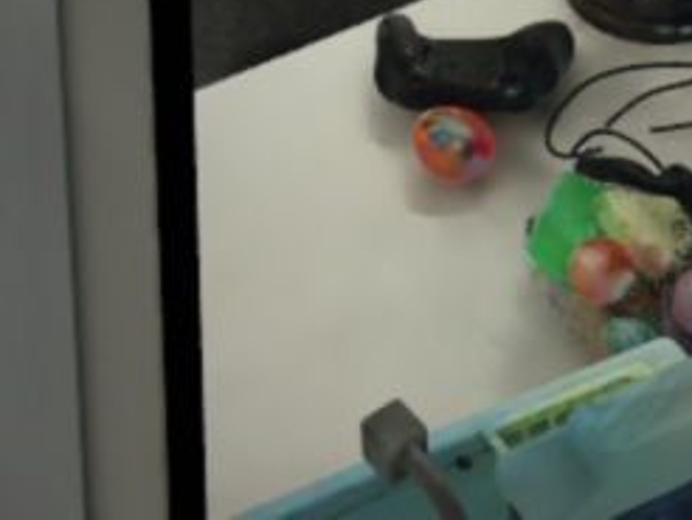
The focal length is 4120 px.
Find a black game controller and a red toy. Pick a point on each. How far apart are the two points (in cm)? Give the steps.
Black game controller: pixel (414, 74), depth ≈ 314.5 cm
Red toy: pixel (448, 158), depth ≈ 309.2 cm
Gap across the image ≈ 7.0 cm
Depth gap = 314.5 - 309.2 = 5.3 cm
Total distance = sqrt(gap across the image^2 + depth gap^2) = sqrt(7.0^2 + 5.3^2) = 8.8 cm
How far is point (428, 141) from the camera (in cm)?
309.6
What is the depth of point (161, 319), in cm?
206.5
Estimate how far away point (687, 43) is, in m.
3.25
